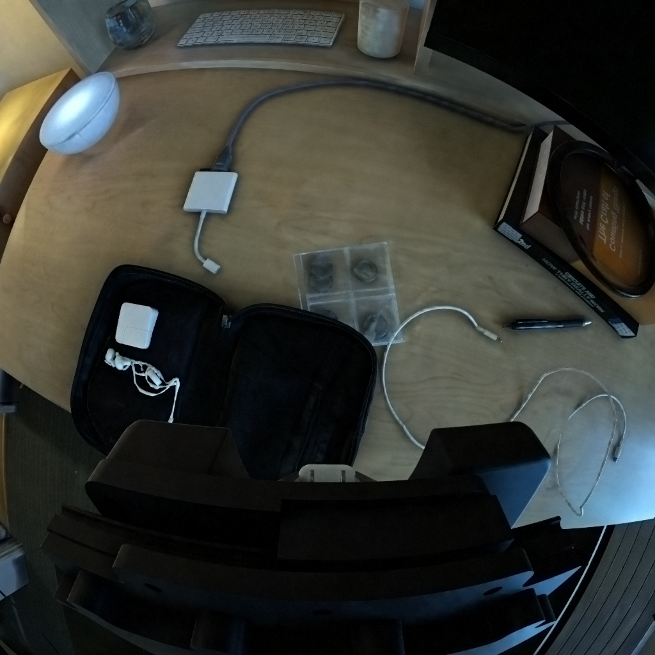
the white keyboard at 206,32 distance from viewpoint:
36.6 cm
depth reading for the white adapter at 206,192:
34.2 cm
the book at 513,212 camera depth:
31.5 cm
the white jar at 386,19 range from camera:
28.5 cm
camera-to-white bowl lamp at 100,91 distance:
30.1 cm
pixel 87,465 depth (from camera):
103.9 cm
